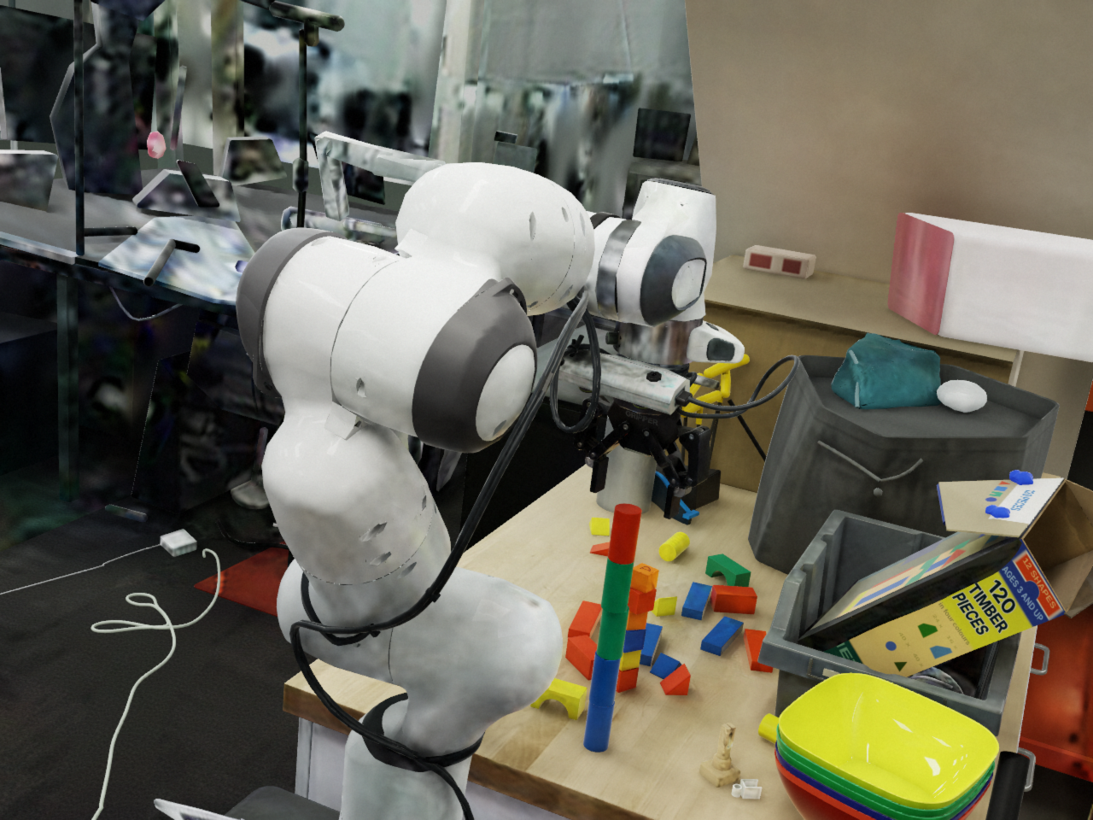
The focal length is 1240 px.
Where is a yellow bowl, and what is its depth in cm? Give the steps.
Location: (928, 773)
Edges: (800, 695), (976, 783)
Span in pixels = sqrt((976 - 800)^2 + (783 - 695)^2) = 197 px
Physical span ≈ 19.9 cm
Depth = focal length * physical span / span in pixels = 1240 * 19.9 / 197 = 125.3 cm
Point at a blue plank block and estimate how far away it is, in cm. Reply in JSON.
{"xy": [721, 640], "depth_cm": 168.4}
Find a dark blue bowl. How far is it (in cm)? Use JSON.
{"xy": [808, 779], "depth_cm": 125.9}
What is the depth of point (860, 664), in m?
1.435
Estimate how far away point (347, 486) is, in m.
0.813
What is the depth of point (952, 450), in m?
1.729
